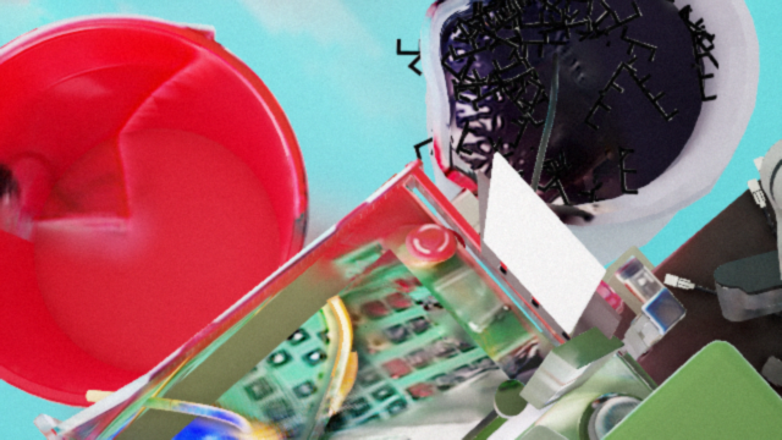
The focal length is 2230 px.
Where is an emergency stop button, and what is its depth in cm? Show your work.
Location: (427, 235)
Edge pixels: (435, 223), (435, 262)
Apparent span = 262 - 223 = 39 px
Real span ≈ 3.3 cm
Depth = focal length · real span / apparent span = 2230 · 3.3 / 39 = 188.7 cm
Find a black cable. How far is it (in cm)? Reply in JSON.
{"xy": [670, 280], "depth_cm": 186.1}
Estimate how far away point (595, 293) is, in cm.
119.8
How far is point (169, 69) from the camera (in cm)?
251.3
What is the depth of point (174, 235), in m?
2.715
